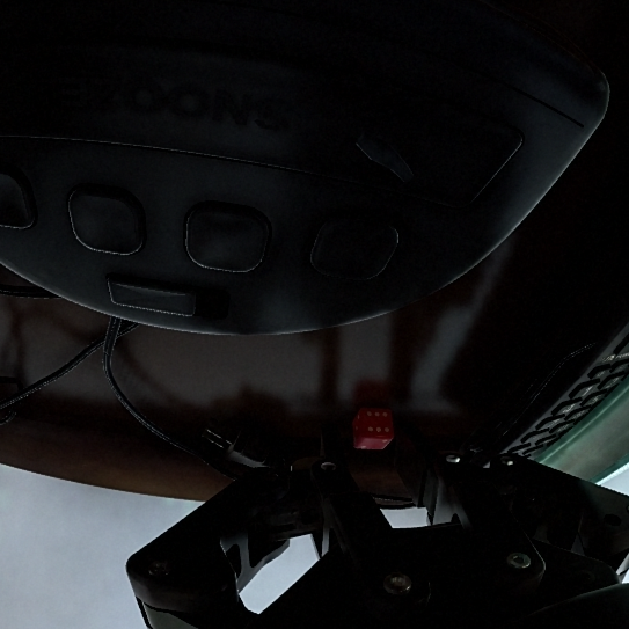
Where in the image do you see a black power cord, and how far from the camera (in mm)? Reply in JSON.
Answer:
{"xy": [108, 339], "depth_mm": 109}

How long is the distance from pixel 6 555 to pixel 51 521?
0.155 feet

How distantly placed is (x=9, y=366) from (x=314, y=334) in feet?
0.472

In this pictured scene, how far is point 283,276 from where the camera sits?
0.161 feet

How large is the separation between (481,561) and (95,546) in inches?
8.96

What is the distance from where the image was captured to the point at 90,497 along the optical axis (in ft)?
0.664

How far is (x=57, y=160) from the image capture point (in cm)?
3.3

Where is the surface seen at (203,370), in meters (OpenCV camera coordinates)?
(-0.041, 0.020, 0.135)

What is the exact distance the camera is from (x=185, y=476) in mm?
173

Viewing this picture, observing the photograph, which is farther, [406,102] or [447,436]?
[447,436]

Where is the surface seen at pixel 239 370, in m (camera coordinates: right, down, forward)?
(-0.027, 0.020, 0.135)

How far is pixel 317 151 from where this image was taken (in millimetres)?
35

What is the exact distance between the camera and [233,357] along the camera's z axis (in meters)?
0.129

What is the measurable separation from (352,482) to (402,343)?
0.048 metres

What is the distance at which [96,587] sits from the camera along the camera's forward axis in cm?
16.4

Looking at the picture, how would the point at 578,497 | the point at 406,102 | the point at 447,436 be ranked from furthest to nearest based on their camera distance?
the point at 447,436 > the point at 578,497 > the point at 406,102

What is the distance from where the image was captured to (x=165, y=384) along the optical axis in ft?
0.469

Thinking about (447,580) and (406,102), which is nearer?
(406,102)
